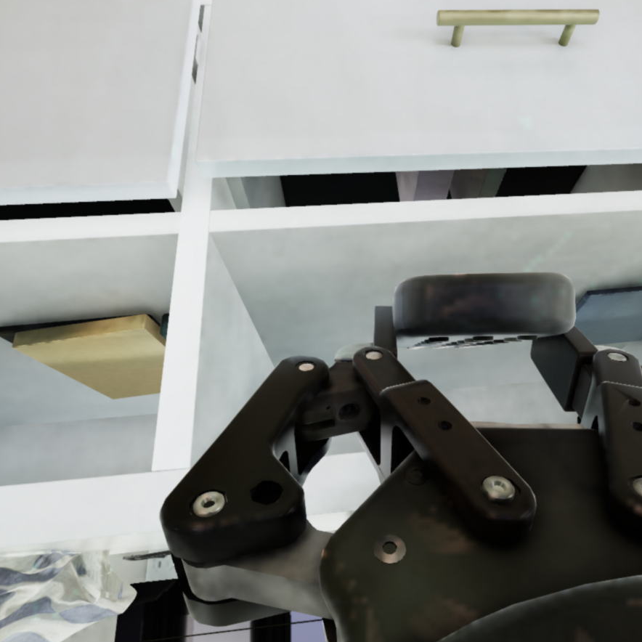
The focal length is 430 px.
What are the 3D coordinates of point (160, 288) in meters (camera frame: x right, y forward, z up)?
(-0.139, 0.407, 0.027)

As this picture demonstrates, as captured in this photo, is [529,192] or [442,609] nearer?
[442,609]

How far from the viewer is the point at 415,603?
2.28 inches

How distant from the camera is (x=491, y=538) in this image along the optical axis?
64 mm

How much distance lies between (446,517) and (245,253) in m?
0.316

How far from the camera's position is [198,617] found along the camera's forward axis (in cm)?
8.2

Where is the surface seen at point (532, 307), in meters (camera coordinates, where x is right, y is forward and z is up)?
(0.061, 0.115, 0.004)

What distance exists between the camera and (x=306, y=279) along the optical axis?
39.9cm

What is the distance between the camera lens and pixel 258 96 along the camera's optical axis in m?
0.344

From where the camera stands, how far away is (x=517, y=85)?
13.31 inches

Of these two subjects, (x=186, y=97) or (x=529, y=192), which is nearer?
(x=186, y=97)

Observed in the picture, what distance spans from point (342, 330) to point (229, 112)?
9.70 inches

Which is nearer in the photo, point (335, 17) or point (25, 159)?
point (25, 159)

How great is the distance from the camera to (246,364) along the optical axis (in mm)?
425

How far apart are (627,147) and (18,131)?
17.93 inches

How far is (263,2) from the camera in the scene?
1.317 feet

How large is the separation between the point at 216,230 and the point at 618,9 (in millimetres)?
423
